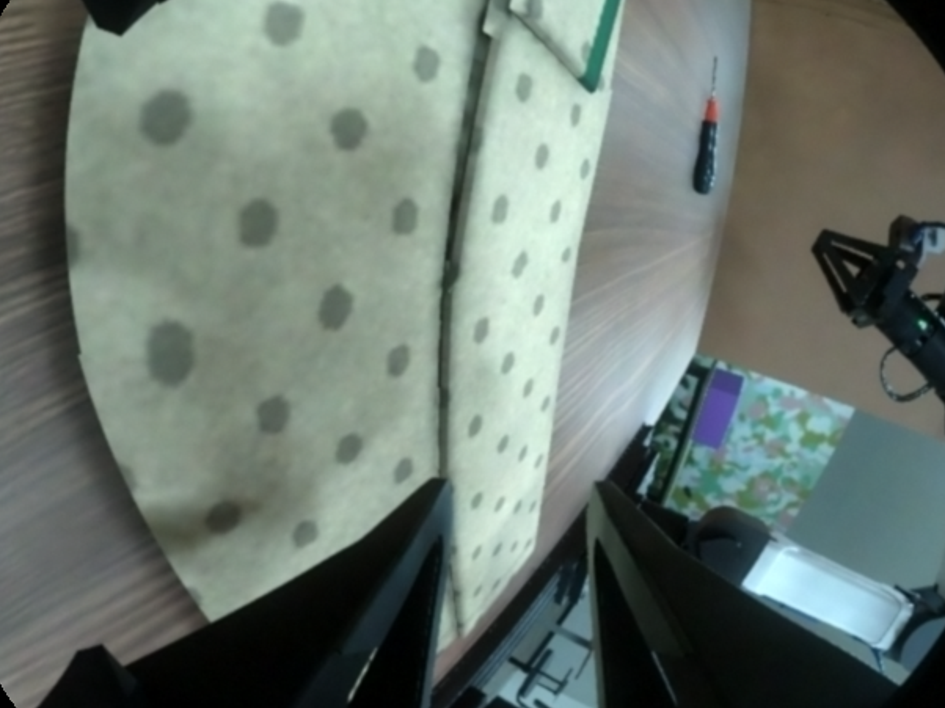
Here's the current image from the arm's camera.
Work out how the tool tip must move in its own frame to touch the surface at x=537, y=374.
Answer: Right by 5 millimetres; down by 11 millimetres; forward by 86 millimetres
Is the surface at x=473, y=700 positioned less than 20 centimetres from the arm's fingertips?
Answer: No
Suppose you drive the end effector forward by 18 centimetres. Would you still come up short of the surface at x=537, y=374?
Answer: No
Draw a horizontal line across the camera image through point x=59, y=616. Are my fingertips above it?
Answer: Yes
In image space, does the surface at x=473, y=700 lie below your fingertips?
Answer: Yes
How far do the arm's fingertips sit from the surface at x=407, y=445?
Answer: 39 millimetres
